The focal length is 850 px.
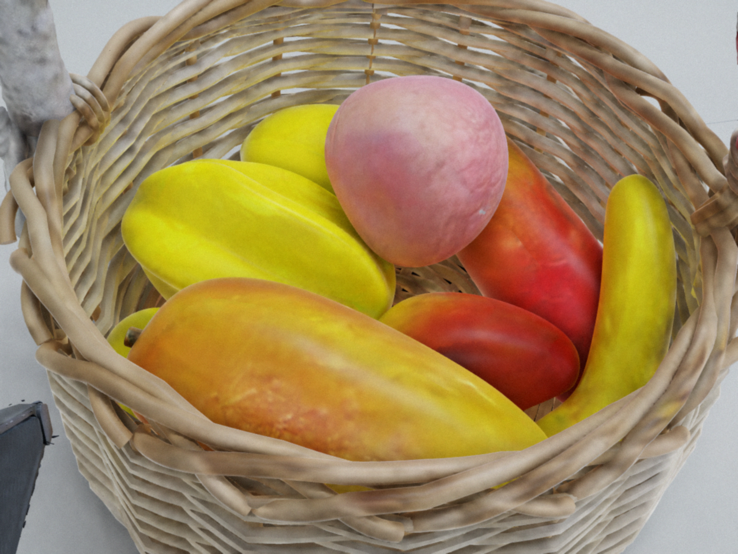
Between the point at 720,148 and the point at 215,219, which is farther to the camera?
the point at 215,219

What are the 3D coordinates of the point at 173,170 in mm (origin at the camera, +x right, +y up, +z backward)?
(-64, 35, -278)

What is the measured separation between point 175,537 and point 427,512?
74 mm

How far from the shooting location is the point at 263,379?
0.682 ft

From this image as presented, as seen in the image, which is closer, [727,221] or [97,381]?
[97,381]

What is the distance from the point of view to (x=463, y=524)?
17.5 centimetres

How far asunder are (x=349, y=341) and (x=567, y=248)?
0.102 meters

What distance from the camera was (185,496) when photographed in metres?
0.197

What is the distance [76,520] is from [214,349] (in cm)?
10.2

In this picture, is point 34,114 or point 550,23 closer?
point 34,114

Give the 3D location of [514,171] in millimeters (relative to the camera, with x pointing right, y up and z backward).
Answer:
(51, 37, -301)

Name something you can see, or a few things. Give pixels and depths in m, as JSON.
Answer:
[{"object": "pink peach", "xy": [419, 137], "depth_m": 0.246}]

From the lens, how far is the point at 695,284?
0.248 meters

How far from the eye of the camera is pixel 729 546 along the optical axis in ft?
0.908

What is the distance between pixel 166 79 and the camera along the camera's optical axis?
287 mm

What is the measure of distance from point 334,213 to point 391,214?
34 millimetres

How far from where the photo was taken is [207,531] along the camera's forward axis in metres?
0.204

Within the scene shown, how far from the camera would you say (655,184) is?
27.7cm
